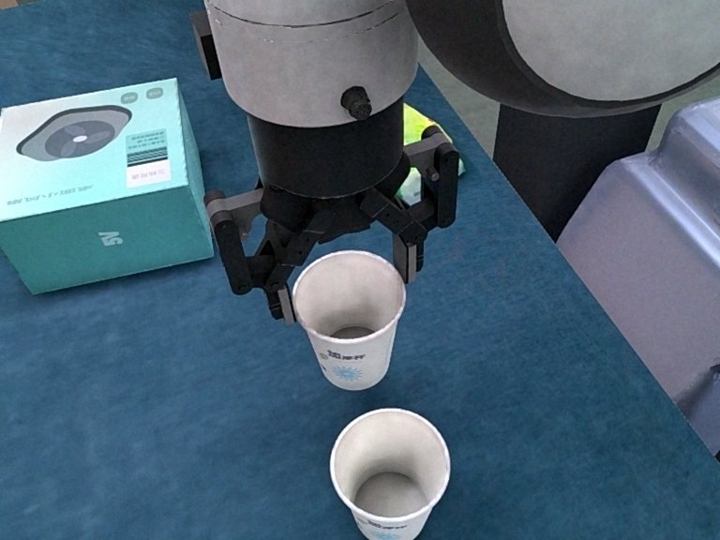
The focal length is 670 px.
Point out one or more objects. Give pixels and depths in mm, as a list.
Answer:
- paper cup (401, 466): 475 mm
- teal green product box (139, 177): 567 mm

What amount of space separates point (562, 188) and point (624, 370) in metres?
0.39

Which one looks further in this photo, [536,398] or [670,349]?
[670,349]

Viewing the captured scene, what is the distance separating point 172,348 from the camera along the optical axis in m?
0.57

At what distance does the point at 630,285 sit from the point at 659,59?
0.65m

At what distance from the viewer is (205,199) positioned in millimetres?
347

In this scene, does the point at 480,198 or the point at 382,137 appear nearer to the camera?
the point at 382,137

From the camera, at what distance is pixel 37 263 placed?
1.920ft

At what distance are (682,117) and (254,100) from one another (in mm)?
571

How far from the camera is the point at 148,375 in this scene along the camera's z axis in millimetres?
551

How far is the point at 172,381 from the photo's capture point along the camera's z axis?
54.7cm

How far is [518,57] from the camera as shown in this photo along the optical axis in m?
0.16

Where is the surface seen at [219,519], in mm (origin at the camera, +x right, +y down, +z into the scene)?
(-98, 175, 473)

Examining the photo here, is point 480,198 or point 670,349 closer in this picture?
point 480,198

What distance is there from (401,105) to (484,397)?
287mm

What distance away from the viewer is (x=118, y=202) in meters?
0.56

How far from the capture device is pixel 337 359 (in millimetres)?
434

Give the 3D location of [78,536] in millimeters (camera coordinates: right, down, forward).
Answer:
(-196, 186, 470)
